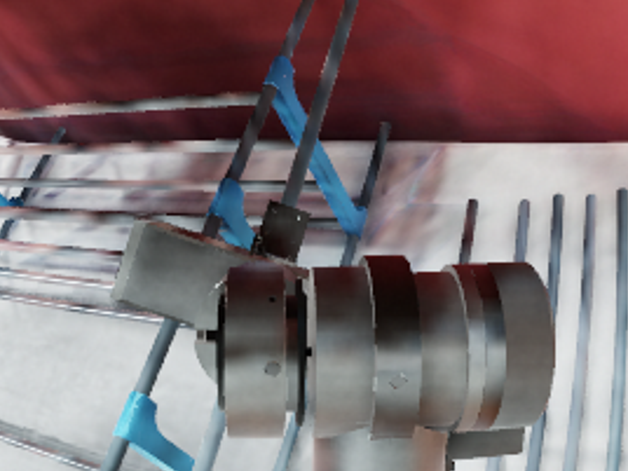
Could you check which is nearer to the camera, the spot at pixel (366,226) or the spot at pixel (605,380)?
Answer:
The spot at pixel (605,380)
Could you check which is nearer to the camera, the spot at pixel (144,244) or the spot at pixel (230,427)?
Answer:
The spot at pixel (230,427)
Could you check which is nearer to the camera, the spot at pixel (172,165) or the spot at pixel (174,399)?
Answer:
The spot at pixel (174,399)
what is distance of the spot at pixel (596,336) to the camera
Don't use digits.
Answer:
Seventy centimetres
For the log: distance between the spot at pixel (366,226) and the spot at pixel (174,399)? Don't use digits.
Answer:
Twenty-nine centimetres
